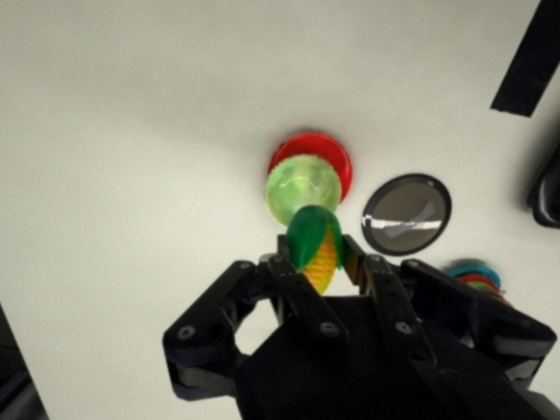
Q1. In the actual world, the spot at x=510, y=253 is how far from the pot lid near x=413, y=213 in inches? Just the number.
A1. 6.7

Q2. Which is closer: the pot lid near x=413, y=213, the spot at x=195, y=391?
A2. spot at x=195, y=391

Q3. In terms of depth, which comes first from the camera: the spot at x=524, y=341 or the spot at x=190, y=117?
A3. spot at x=524, y=341

